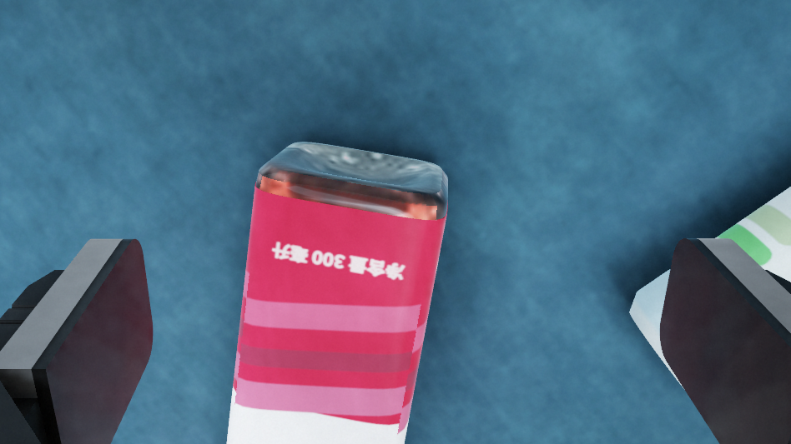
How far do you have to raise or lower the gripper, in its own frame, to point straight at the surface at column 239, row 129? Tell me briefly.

You'd move 0.7 in down.

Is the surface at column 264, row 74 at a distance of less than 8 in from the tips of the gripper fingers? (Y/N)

Y

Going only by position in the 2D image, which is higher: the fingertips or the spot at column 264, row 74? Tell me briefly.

The spot at column 264, row 74 is higher in the 2D image.

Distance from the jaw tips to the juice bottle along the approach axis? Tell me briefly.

Estimated 2.9 in.

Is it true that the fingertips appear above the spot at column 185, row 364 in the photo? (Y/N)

Y.

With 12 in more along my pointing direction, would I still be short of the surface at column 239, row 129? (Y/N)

N

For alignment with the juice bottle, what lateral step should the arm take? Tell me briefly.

About 0.5 in to the left, I think.

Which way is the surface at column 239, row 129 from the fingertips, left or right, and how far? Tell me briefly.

That's 2.0 in to the left.

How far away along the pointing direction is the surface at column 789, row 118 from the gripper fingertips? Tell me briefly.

Looks like 4.7 in.

